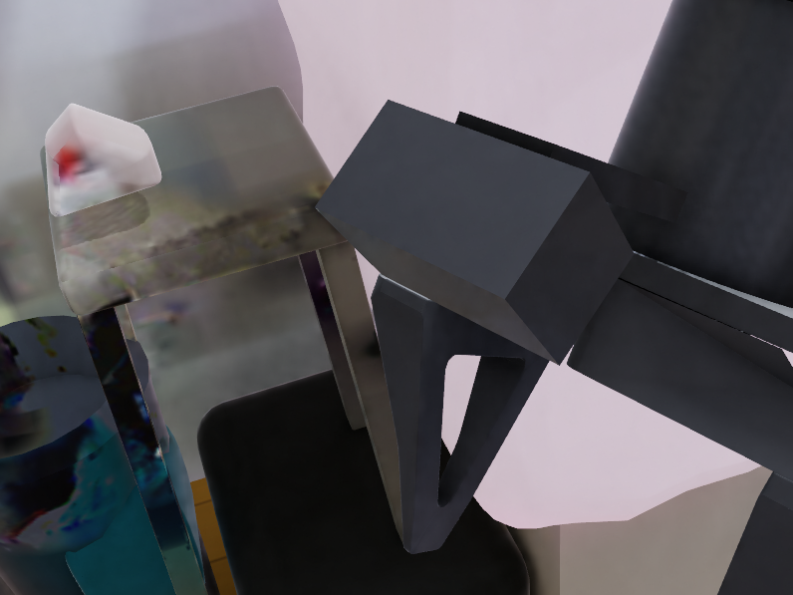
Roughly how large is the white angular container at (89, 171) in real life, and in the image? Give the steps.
Physical size ≈ 8.2 cm
Edges: (47, 166), (146, 133)
Size in the image = √((146 − 47)² + (166 − 133)²) = 104 px
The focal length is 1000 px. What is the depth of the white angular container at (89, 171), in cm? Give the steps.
Depth = focal length × physical size / size in the image = 1000 × 8.2 / 104 = 78.8 cm
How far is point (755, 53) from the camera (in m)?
0.19
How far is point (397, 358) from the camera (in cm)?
25.3
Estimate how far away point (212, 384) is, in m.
1.46
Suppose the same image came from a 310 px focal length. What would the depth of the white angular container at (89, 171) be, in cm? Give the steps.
Depth = focal length × physical size / size in the image = 310 × 8.2 / 104 = 24.4 cm
